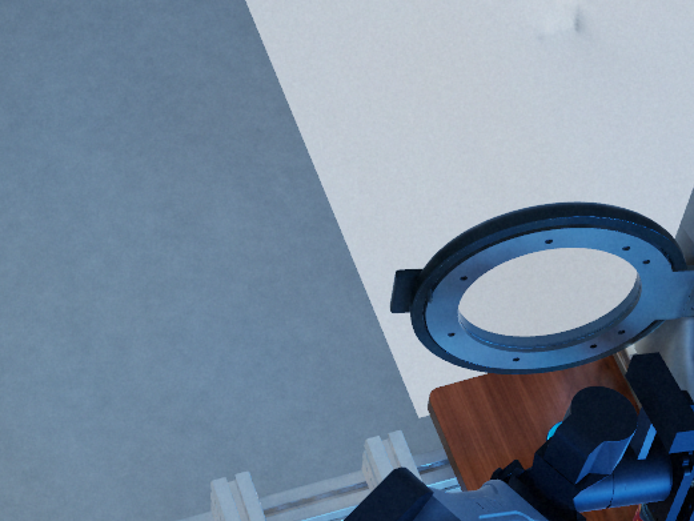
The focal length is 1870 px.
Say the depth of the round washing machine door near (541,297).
About 6 feet.
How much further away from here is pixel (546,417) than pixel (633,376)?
About 1 foot.
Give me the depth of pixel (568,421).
About 5 feet.
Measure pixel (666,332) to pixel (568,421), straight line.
About 1 foot.
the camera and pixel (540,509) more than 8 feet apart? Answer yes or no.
No.
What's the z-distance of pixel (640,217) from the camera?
About 5 feet.
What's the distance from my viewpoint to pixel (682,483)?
About 5 feet.
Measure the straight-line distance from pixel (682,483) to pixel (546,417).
About 1 foot.
